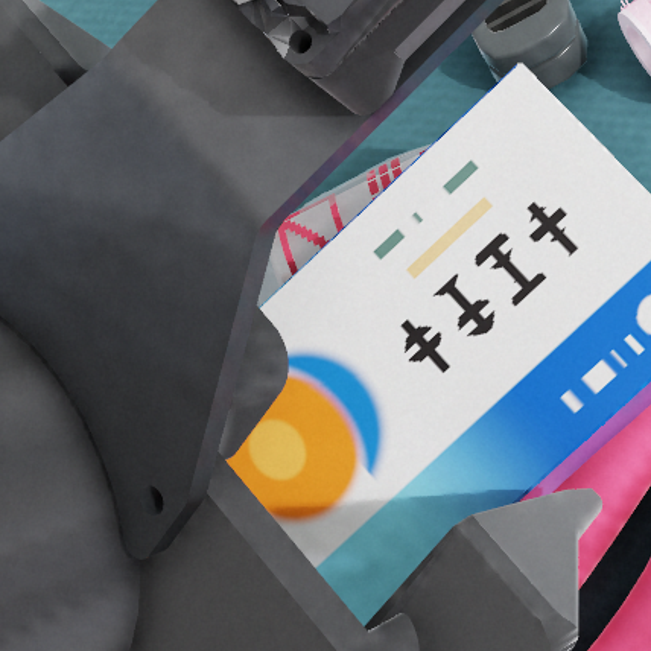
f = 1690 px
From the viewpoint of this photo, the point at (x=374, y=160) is 374 millimetres away.
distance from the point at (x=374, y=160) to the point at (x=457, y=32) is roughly 212 millimetres
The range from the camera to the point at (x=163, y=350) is 177 millimetres.
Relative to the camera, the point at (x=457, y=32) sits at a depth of 163 millimetres.
